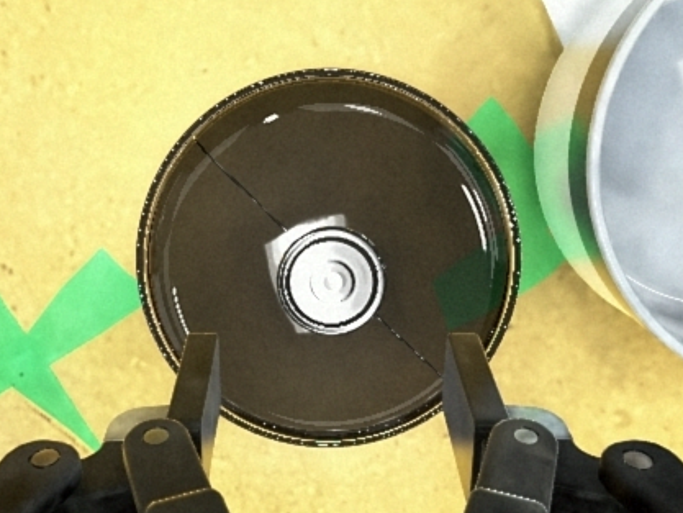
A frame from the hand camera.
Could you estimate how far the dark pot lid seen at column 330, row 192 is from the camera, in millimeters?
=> It's roughly 239 mm from the lens.
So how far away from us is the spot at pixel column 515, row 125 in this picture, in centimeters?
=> About 25.7 cm from the camera.
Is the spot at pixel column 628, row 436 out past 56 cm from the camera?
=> Nope
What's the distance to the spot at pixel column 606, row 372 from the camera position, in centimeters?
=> Depth: 27.4 cm.
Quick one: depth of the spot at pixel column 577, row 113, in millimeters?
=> Around 211 mm.
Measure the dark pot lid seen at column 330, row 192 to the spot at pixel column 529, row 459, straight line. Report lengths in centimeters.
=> They're about 11.6 cm apart.
